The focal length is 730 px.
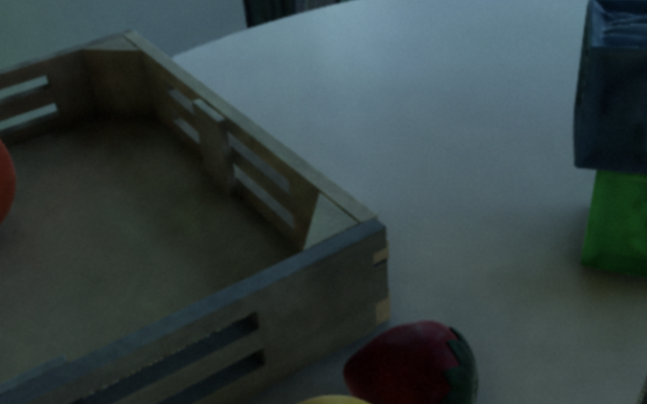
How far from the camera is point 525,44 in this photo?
21.54 inches

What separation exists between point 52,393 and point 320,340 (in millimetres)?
111

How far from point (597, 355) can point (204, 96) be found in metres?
0.236

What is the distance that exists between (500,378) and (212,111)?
0.647 feet

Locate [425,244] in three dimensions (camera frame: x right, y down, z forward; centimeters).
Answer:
(5.1, 2.1, 36.8)

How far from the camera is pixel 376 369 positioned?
10.23 inches

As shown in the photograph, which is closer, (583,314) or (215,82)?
(583,314)

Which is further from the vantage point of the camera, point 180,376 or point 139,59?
point 139,59

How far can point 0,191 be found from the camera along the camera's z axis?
0.369 meters

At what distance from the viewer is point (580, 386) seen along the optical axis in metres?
0.291

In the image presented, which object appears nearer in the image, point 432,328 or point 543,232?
point 432,328

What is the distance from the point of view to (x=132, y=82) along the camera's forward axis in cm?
47.6

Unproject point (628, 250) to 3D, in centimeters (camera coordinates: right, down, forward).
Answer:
(13.8, 2.2, 33.7)

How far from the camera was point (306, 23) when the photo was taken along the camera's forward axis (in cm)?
61.4

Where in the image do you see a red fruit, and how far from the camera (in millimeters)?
(392,373), 254 millimeters

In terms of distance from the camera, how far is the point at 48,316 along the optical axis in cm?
33.7

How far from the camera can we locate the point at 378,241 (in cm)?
29.6

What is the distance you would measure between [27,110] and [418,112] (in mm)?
253
